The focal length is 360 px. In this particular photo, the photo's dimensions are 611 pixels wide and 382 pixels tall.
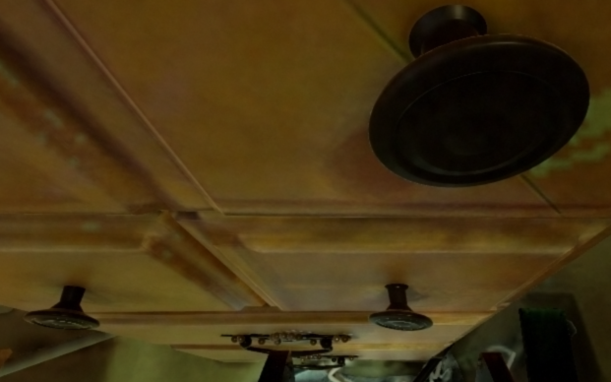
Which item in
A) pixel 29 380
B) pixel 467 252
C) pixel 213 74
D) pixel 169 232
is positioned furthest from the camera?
pixel 29 380

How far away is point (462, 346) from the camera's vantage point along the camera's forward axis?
598mm

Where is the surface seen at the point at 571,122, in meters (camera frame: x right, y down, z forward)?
(0.039, -0.010, 0.048)

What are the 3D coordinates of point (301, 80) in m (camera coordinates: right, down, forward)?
(0.000, -0.021, 0.076)

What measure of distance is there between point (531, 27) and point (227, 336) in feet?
1.135

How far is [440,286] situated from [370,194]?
0.106 meters

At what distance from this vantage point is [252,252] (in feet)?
0.522

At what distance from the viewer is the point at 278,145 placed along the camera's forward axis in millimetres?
94

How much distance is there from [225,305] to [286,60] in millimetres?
211

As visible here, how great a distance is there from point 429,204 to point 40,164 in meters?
0.110

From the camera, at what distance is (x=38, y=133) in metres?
0.105

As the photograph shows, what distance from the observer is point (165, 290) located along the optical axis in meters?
0.224

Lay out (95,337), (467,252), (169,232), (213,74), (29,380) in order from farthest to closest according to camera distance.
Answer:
1. (29,380)
2. (95,337)
3. (169,232)
4. (467,252)
5. (213,74)

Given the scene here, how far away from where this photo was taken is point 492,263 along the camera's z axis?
0.150 m

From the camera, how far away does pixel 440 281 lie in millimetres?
177

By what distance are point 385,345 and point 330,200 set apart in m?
0.357

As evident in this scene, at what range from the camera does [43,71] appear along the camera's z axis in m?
0.093

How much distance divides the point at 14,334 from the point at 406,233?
34.38 inches

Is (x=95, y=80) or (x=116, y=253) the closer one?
(x=95, y=80)

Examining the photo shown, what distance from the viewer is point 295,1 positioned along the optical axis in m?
0.062

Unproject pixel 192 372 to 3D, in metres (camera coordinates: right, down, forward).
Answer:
(-0.190, 0.324, 0.668)

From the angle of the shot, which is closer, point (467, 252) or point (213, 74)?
point (213, 74)

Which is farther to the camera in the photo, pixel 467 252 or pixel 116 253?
pixel 116 253
